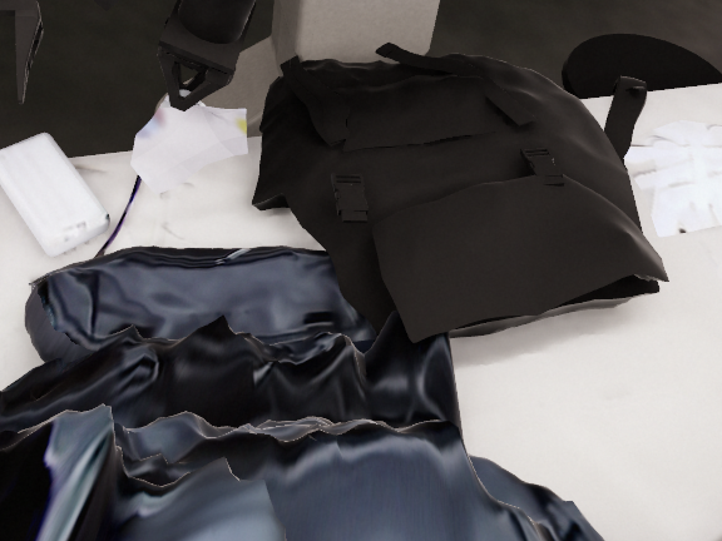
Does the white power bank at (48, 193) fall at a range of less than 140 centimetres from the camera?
Yes.
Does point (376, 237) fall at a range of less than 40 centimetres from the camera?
No.
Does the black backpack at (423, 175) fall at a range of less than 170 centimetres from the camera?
Yes.
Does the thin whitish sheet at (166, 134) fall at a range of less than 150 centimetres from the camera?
Yes.
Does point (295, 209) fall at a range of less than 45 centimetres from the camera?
No.
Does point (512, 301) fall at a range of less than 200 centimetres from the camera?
Yes.
